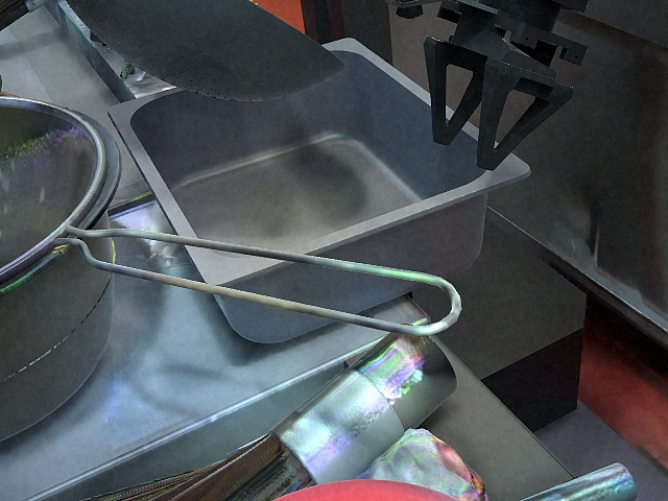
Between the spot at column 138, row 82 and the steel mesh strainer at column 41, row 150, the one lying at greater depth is the spot at column 138, row 82.
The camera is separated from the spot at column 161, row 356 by 0.669 meters.
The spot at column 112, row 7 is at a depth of 0.580 meters.
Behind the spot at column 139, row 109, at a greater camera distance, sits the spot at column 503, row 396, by 0.625 meters.
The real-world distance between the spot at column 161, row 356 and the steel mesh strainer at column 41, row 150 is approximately 0.191 meters.
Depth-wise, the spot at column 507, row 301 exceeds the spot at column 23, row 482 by 0.935 meters.
